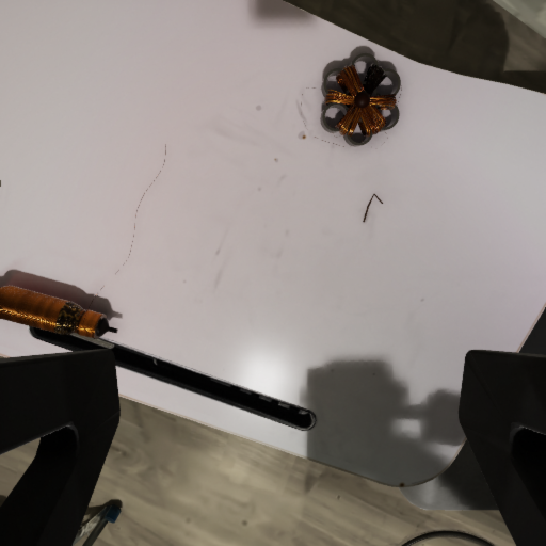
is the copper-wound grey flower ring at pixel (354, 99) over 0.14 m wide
no
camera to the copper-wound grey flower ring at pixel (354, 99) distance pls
The copper-wound grey flower ring at pixel (354, 99) sits about 292 mm away.
